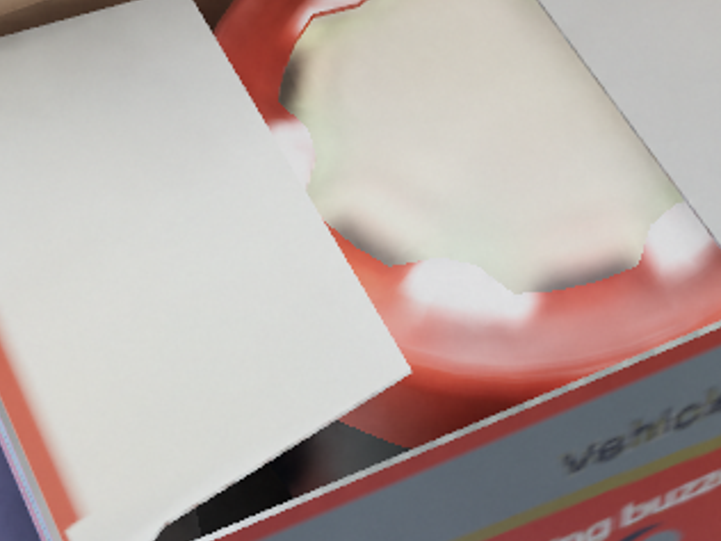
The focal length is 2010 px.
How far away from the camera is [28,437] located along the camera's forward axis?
0.142 meters

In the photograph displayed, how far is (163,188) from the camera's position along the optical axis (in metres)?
0.154

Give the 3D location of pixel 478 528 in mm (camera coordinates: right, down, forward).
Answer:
(9, 19, 152)

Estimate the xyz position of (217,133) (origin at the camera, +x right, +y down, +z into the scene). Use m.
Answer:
(-0.011, -0.011, 0.157)

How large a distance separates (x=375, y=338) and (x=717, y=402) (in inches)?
1.10

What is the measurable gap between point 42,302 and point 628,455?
4.6 centimetres

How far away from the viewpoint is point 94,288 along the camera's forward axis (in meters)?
0.149

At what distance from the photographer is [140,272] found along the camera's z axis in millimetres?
150

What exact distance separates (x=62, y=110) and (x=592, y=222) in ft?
0.140

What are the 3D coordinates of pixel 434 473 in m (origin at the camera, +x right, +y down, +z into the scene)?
(0.005, 0.014, 0.143)

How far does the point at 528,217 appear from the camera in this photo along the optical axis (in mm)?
152

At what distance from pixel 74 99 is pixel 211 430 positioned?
0.033 metres

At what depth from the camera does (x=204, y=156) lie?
0.510 ft

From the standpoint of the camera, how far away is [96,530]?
13.8cm

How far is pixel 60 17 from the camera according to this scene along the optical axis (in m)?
0.169

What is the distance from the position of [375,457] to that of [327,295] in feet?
0.064

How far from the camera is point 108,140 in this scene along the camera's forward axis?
15.7 cm
